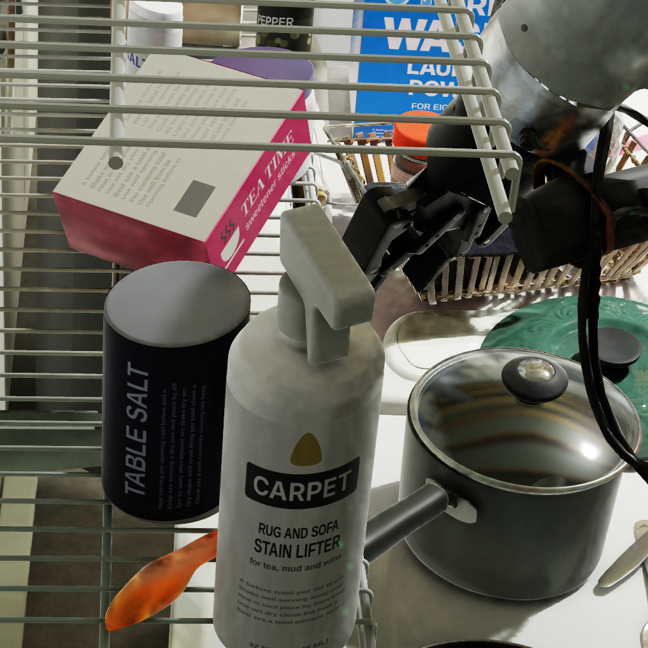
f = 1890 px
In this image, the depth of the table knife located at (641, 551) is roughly 5 ft.
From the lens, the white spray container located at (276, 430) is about 3 ft away.
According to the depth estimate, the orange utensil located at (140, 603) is 3 ft from the camera.
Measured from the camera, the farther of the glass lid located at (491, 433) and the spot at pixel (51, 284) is the spot at pixel (51, 284).
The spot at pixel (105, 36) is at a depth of 9 ft.
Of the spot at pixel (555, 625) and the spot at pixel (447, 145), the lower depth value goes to the spot at pixel (447, 145).
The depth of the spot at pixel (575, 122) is 3 ft.
